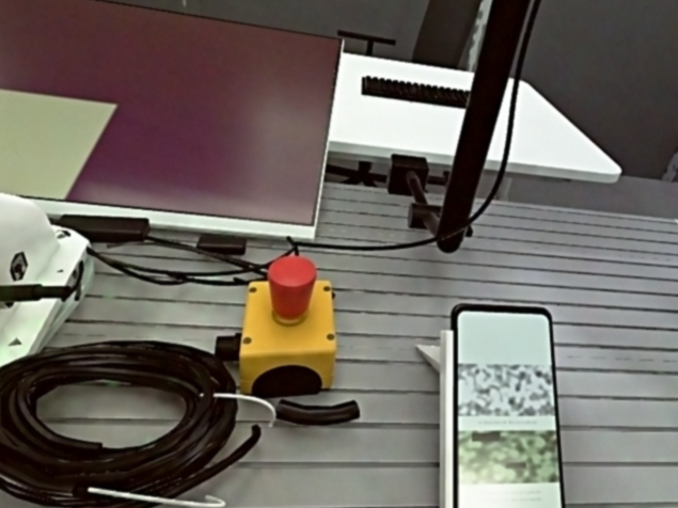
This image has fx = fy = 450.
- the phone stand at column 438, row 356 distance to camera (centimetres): 38.9
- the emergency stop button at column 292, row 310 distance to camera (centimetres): 36.2
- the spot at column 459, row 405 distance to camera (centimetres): 32.0
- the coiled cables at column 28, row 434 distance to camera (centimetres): 32.5
